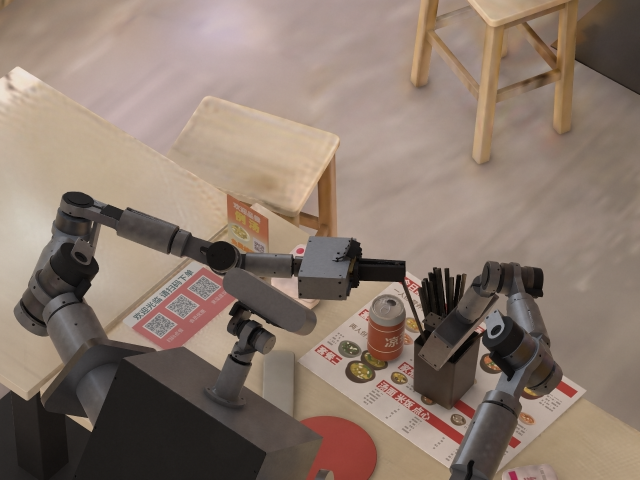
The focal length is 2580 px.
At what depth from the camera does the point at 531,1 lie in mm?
5757

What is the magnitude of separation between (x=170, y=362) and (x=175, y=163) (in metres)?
1.010

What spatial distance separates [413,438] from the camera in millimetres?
4498

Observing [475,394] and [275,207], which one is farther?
[275,207]

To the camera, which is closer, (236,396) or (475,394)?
(236,396)

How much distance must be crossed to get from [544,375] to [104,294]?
1064 millimetres

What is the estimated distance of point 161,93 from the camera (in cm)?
616.5

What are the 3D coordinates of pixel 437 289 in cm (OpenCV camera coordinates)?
(20.5, 8.6, 449.6)

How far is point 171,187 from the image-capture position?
4.904m

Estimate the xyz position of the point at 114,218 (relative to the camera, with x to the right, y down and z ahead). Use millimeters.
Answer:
(-354, -37, 4450)

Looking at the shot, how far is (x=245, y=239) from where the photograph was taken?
472.8 centimetres

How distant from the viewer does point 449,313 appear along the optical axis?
4.320 m

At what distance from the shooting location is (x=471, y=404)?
14.944 feet

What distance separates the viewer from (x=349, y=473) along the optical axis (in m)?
4.437

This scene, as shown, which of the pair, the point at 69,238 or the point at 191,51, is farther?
the point at 191,51

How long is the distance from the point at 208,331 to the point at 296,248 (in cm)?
23.1

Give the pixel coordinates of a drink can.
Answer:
[389, 314]

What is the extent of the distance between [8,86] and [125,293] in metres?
0.602
